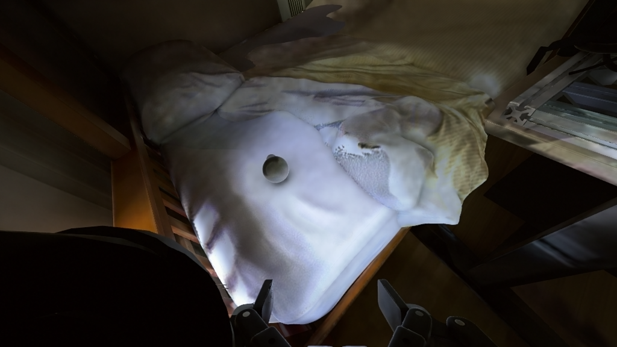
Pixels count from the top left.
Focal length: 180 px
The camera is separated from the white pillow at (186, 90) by 68 cm.
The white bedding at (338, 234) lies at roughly 33 cm from the camera.
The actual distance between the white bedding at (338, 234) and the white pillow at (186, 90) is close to 76 cm.
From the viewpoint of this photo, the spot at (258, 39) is 127 cm away.
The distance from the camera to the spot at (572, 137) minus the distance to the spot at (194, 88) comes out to -39 cm.
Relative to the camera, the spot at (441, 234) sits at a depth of 91 cm.
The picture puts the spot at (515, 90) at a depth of 40 cm.
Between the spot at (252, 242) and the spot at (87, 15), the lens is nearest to the spot at (252, 242).
